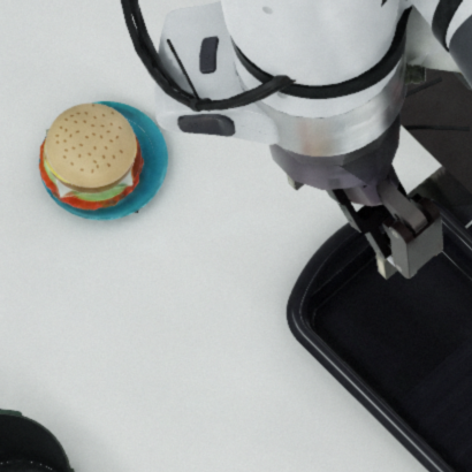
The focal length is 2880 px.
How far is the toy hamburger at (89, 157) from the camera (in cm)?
224.9
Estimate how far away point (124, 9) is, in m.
1.513
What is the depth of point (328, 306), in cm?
218.0
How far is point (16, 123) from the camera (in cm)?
223.6
